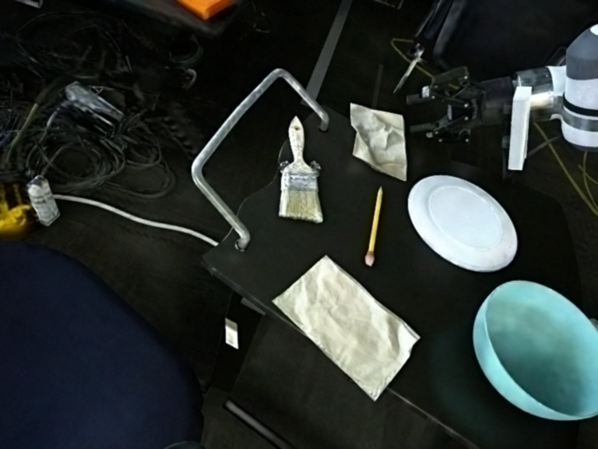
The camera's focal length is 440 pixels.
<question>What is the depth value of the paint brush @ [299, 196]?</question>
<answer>63.8 centimeters</answer>
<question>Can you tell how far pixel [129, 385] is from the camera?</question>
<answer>66.5 centimeters</answer>
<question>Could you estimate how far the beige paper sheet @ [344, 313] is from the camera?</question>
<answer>55.4 centimeters</answer>
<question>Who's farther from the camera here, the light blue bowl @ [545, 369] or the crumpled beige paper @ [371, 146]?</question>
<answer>the crumpled beige paper</answer>
